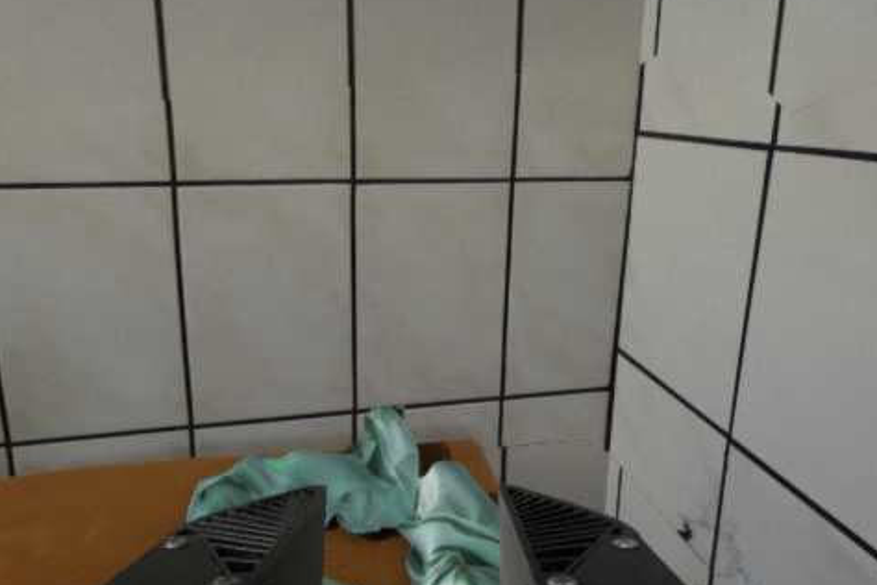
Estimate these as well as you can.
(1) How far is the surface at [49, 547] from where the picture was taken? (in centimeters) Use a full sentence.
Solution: The range from the camera to the surface at [49, 547] is 40.8 centimetres.
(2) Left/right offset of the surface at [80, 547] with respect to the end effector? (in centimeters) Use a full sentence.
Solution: The left/right gap between the gripper fingers and the surface at [80, 547] measures 23.5 centimetres to the left.
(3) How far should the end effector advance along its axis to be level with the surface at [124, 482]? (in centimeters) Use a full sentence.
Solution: The along-axis distance from the fingertips to the surface at [124, 482] works out to 32.6 centimetres.
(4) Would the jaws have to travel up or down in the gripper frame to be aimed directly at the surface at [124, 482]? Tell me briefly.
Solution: You'd move down.
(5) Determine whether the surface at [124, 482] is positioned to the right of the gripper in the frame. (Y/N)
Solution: N
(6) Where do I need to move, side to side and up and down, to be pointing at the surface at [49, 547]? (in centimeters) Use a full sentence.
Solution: Depth aside, aligning with the surface at [49, 547] needs a move of 25.5 centimetres to the left and 8.9 centimetres down.
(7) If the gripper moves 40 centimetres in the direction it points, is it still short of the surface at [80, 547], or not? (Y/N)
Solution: N
